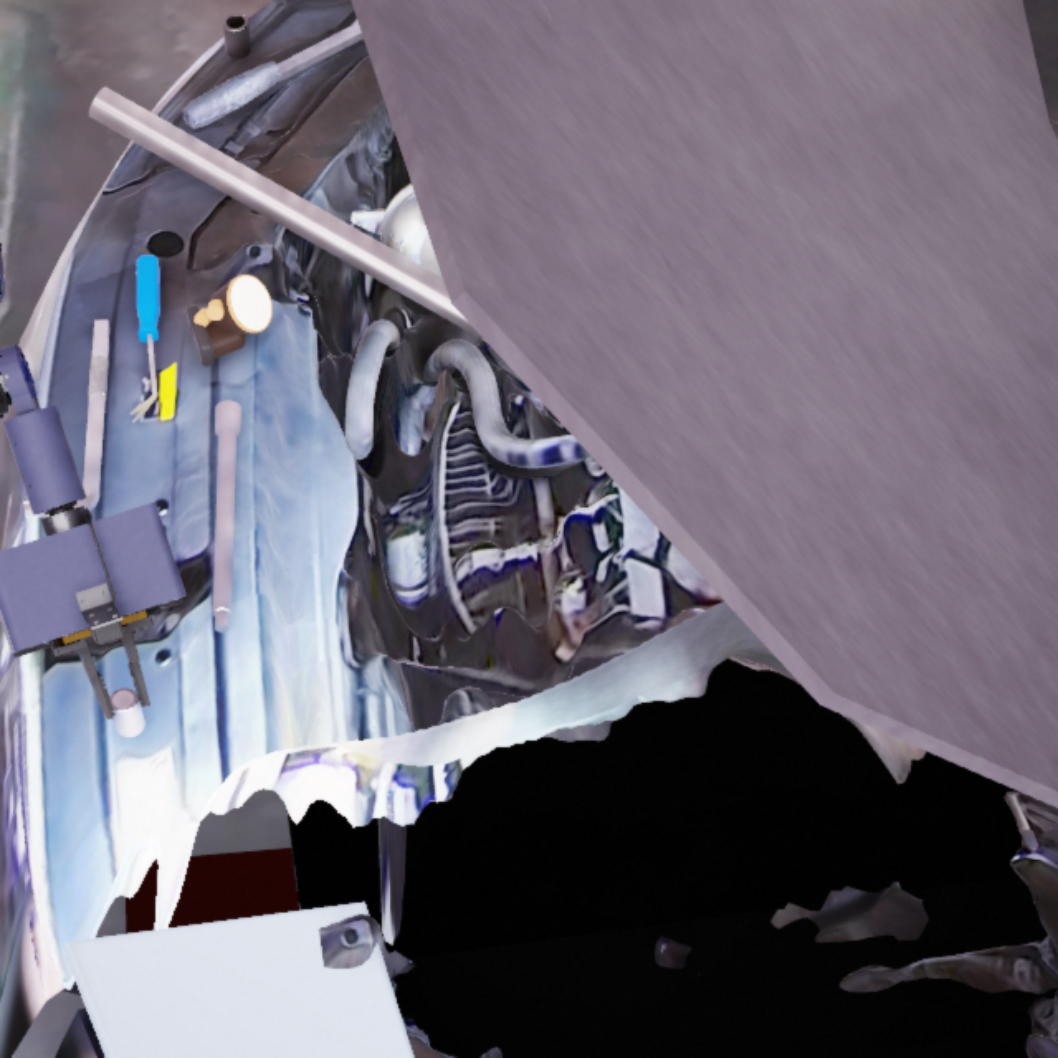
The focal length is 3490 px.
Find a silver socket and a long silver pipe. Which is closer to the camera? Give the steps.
Silver socket: at (128, 721), depth ≈ 292.0 cm
Long silver pipe: at (328, 233), depth ≈ 332.8 cm
Comparison: 292.0 < 332.8
Answer: silver socket
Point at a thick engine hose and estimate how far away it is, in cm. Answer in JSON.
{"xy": [529, 458], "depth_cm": 321.2}
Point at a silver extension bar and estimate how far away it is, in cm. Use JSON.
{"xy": [225, 462], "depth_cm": 310.7}
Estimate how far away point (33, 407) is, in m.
2.891
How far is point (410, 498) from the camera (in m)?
3.271
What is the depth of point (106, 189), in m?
3.414
